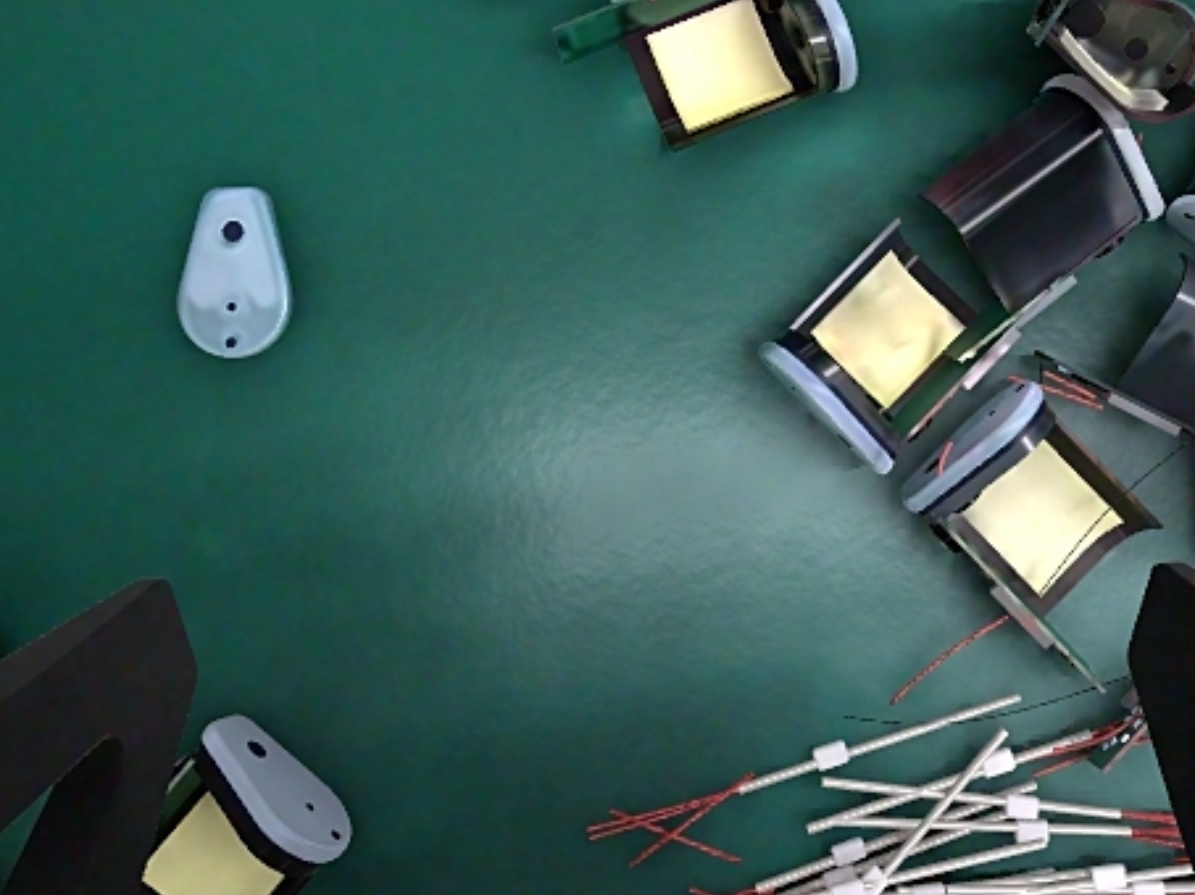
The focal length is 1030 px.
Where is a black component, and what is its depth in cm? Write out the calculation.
Pixel: (1022, 230)
Opposite edges: (968, 155), (1073, 284)
Apparent span = sqrt((1073 - 968)^2 + (284 - 155)^2) = 166 px
Actual span: about 3.4 cm
Distance from the camera = focal length * actual span / apparent span = 1030 * 3.4 / 166 = 21.1 cm
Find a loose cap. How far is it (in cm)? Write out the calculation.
Pixel: (246, 264)
Opposite edges: (234, 187), (234, 357)
Apparent span = 357 - 187 = 170 px
Actual span: about 3.6 cm
Distance from the camera = focal length * actual span / apparent span = 1030 * 3.6 / 170 = 21.8 cm
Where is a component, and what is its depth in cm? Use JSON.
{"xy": [730, 59], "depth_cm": 22.3}
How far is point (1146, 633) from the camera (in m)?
0.106
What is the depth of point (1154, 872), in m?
0.210
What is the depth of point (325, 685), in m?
0.216
